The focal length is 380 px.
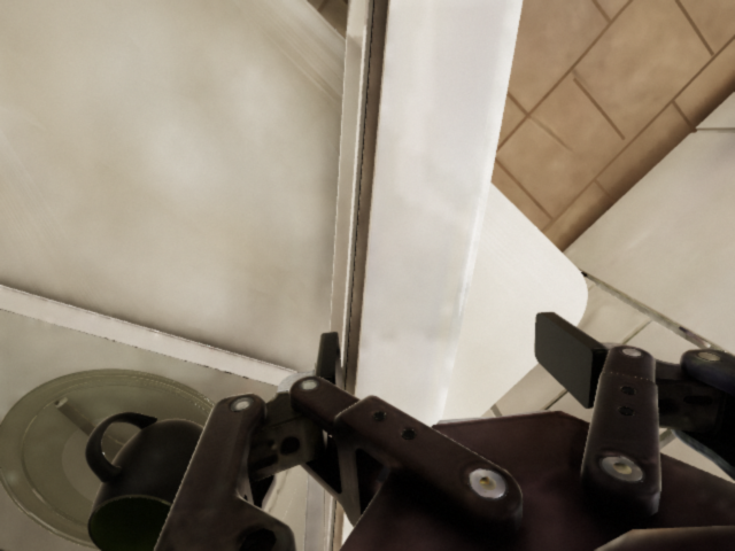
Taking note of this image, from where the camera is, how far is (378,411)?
8.9 centimetres

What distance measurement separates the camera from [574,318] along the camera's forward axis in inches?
19.85

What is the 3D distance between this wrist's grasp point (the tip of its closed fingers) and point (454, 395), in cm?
39.7

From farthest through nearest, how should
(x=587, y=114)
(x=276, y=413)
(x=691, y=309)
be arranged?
(x=587, y=114) > (x=691, y=309) > (x=276, y=413)

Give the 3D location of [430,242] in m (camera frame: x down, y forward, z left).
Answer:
(-0.011, 0.126, -0.021)

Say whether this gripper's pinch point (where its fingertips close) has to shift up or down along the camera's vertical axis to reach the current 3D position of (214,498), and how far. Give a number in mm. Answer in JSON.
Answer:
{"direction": "down", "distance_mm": 18}

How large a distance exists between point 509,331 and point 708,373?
411mm

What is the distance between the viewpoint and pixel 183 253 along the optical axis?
1.394 feet

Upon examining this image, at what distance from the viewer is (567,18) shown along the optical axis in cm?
104.9

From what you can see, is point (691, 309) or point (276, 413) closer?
point (276, 413)

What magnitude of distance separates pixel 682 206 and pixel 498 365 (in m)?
0.82

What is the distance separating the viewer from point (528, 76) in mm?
1091

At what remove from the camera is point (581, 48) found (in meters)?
1.08

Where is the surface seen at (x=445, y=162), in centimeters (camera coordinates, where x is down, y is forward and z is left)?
(-3.5, 11.7, -2.4)

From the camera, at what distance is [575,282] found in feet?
1.59

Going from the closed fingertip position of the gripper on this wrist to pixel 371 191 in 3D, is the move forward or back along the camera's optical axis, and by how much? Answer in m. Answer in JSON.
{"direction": "back", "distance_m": 0.048}

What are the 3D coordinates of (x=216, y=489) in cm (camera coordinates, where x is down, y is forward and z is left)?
(4.3, 7.5, 3.0)

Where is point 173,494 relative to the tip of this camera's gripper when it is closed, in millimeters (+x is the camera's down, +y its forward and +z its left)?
(175, 176, 206)

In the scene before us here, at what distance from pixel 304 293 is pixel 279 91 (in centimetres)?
22.0

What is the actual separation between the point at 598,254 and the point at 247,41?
3.503ft

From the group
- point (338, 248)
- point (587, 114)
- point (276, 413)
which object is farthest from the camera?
point (587, 114)

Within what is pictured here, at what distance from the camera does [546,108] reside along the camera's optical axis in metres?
1.13

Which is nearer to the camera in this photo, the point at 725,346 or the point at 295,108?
the point at 295,108

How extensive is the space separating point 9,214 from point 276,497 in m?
0.43

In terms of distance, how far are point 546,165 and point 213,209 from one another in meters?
1.10

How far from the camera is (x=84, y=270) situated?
0.42m

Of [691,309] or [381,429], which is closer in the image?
[381,429]
